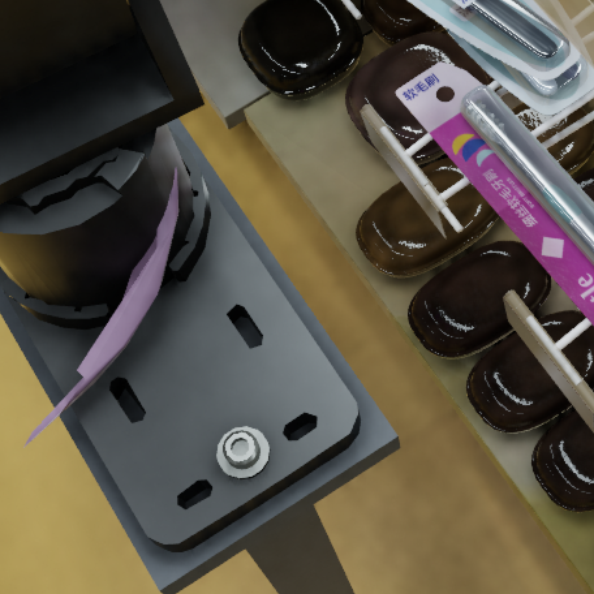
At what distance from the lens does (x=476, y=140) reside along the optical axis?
0.788m

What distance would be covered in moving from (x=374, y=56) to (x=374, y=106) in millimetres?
117

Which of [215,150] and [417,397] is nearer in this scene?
[417,397]

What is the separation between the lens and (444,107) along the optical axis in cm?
79.8

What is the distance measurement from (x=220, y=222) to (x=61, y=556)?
3.752 ft

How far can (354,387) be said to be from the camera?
1.312 feet

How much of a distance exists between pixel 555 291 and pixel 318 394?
1065mm

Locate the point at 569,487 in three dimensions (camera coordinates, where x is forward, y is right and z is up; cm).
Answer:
(129.2, 25.7, -18.0)

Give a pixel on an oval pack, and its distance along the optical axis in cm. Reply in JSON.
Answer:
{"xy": [499, 31], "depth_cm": 78.6}

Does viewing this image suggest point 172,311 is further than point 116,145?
Yes

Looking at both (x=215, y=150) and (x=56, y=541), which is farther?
(x=215, y=150)

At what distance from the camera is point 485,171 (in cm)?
77.9

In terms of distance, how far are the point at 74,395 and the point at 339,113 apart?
1178 mm

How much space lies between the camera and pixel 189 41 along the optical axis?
1.598 meters

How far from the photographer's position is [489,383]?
134.0 cm

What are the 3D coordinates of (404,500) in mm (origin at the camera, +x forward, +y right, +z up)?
(1469, 115, -218)

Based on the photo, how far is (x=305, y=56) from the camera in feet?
4.917

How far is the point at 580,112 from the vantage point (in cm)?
144.4
